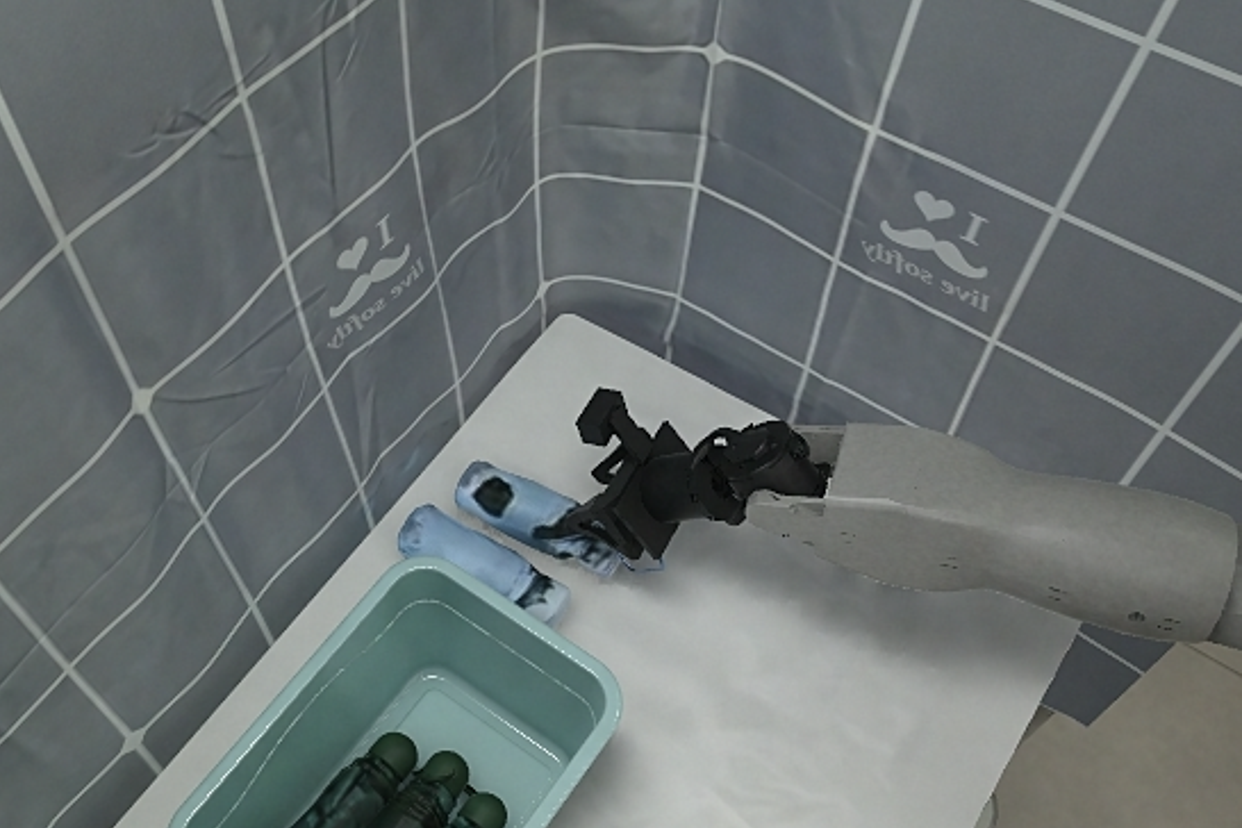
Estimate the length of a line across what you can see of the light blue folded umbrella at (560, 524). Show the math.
Actual size ≈ 5.8 cm
Edge pixels: (546, 554), (573, 500)
Apparent size = √((573 − 546)² + (554 − 500)²) = 60 px
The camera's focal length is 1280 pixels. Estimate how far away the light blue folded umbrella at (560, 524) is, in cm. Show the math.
Distance = focal length × actual size ÷ apparent size = 1280 × 5.8 ÷ 60 = 123.7 cm
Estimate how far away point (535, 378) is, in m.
1.34
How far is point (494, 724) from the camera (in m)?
1.14
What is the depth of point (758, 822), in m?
1.10
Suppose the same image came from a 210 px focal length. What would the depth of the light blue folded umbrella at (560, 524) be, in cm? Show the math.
Distance = focal length × actual size ÷ apparent size = 210 × 5.8 ÷ 60 = 20.3 cm
